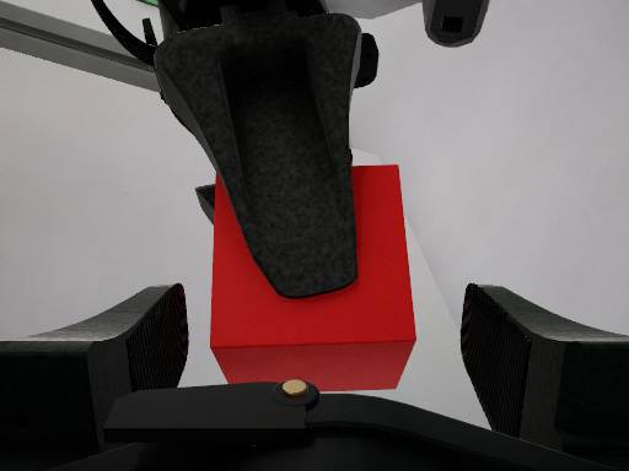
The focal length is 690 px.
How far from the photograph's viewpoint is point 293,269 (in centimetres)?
16.7

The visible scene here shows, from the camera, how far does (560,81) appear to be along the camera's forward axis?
0.611 meters

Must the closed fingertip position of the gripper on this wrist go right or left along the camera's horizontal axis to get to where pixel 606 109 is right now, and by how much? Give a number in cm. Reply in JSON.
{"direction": "right", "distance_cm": 23.5}

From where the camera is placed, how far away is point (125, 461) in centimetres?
9.6

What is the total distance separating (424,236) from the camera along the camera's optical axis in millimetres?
746

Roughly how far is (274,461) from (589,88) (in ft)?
1.861

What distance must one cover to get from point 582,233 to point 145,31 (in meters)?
0.450

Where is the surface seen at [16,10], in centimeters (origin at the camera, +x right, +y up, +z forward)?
(-32.0, 24.2, 73.8)

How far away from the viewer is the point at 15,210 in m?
0.517

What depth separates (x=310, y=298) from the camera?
6.57 inches

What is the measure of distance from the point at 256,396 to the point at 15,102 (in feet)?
1.953

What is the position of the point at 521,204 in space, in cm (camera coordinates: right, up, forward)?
(18.8, 2.8, 62.4)

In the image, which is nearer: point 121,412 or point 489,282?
point 121,412

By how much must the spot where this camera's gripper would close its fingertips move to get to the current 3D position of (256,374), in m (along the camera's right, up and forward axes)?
(-0.018, -0.017, 0.000)

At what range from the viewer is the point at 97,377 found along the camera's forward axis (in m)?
0.116

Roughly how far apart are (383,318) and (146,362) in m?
0.056

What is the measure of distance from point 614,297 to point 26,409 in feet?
1.601

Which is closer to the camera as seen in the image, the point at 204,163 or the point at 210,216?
the point at 210,216

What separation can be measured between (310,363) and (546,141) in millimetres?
497

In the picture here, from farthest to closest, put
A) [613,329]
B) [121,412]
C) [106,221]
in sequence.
[106,221] → [613,329] → [121,412]

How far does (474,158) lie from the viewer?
69.6 cm

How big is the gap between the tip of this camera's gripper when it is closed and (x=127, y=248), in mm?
388

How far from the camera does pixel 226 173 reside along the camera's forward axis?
0.563 feet

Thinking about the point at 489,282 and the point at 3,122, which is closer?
the point at 3,122

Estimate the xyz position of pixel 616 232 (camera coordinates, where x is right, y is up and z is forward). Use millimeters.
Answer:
(232, 2, 528)

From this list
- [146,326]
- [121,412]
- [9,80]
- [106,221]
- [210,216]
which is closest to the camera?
[121,412]

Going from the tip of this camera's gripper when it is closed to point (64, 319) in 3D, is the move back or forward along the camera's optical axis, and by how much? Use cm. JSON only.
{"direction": "forward", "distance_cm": 28.1}
